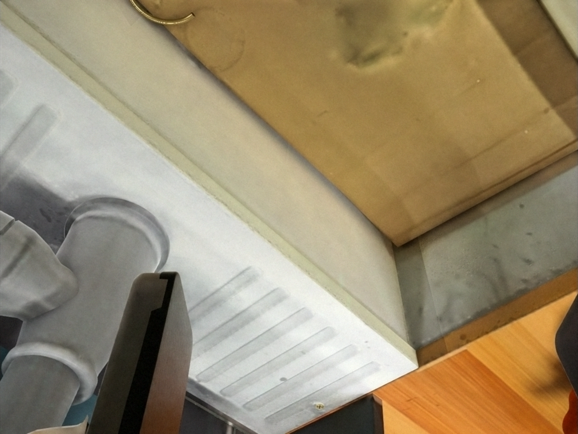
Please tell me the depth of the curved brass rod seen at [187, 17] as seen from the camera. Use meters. 0.267 m.
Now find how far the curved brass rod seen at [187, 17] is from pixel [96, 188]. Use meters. 0.111 m.
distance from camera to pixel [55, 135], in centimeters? 20.1 cm.
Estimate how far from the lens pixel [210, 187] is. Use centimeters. 21.9 cm.
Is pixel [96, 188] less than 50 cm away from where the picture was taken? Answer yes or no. Yes.
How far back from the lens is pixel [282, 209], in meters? 0.267 m.
